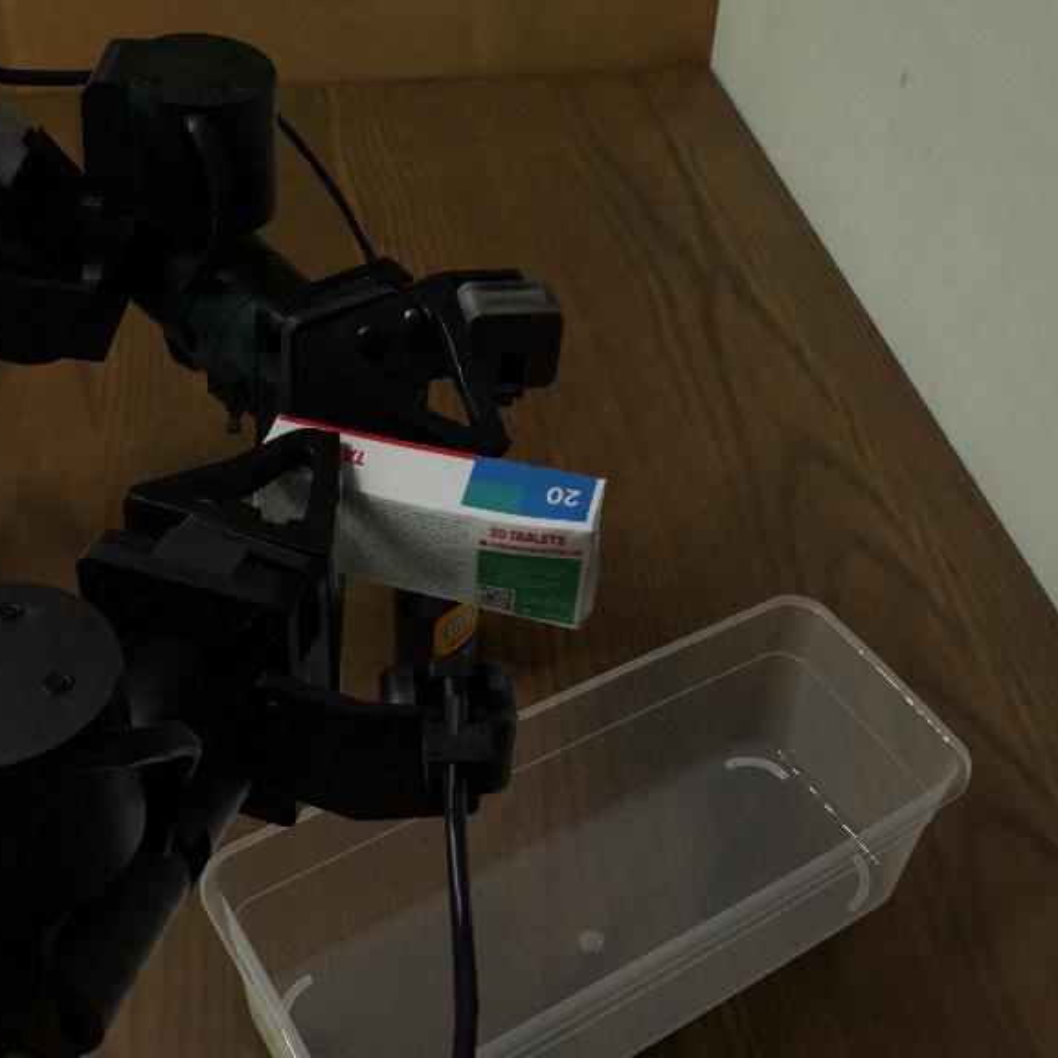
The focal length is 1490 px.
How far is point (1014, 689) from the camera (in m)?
0.830
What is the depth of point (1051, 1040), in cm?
67.6
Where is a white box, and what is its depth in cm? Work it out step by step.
Position in the image: (495, 553)
Endpoints: (415, 591), (444, 448)
Span in the image = √((444 - 415)² + (591 - 448)²) = 146 px
Real span ≈ 5.3 cm
Distance = focal length × real span / span in the image = 1490 × 5.3 / 146 = 54.1 cm
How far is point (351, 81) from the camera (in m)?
1.260
